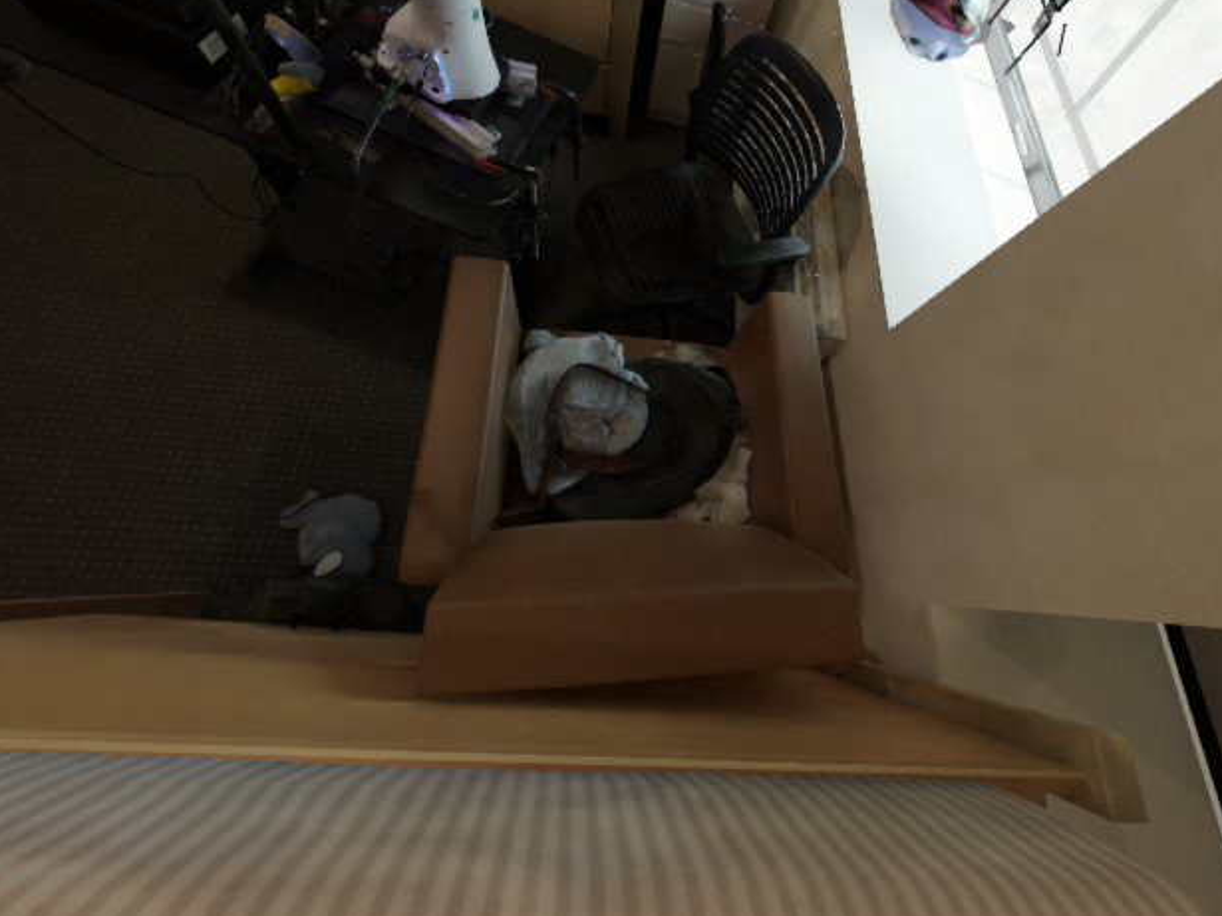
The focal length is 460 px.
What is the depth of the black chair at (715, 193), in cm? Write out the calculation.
Actual size ≈ 86.1 cm
Opposite edges: (633, 313), (806, 60)
Apparent size = √((806 − 633)² + (313 − 60)²) = 306 px
Distance from the camera = focal length × actual size ÷ apparent size = 460 × 86.1 ÷ 306 = 129.4 cm
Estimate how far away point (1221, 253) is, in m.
0.467
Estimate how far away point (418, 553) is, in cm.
72.3
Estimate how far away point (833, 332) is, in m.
1.132
